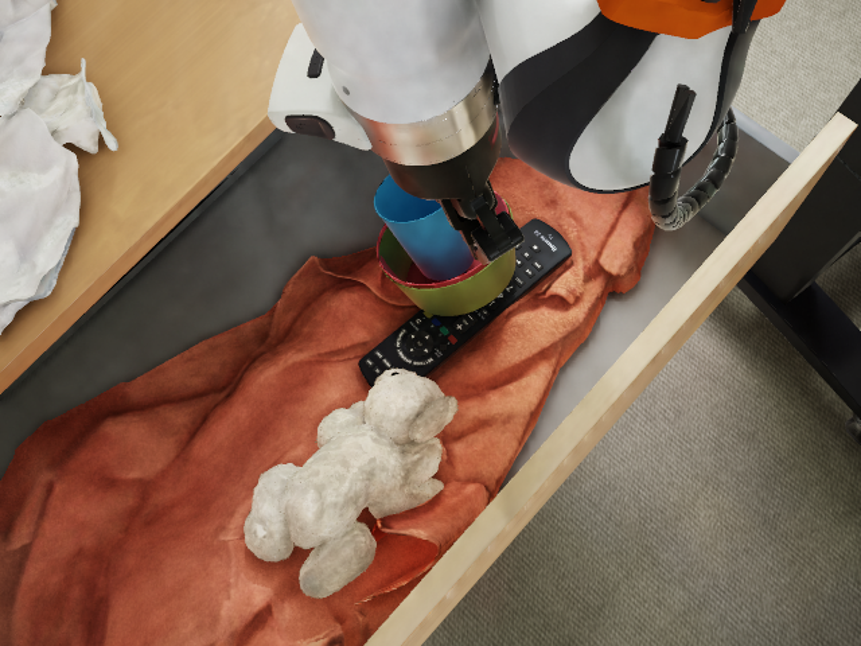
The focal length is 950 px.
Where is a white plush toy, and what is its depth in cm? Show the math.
Position in the image: (369, 458)
Edge pixels: (276, 561), (439, 387)
Apparent span = √((439 − 276)² + (561 − 387)²) = 238 px
Actual span ≈ 18.0 cm
Depth = focal length × actual span ÷ apparent span = 950 × 18.0 ÷ 238 = 71.8 cm
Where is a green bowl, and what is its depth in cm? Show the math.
Position in the image: (463, 296)
Edge pixels: (406, 294), (512, 277)
Apparent span = √((512 − 406)² + (294 − 277)²) = 107 px
Actual span ≈ 9.1 cm
Depth = focal length × actual span ÷ apparent span = 950 × 9.1 ÷ 107 = 80.8 cm
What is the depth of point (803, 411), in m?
1.31
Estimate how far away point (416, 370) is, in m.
0.80
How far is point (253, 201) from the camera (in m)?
0.91
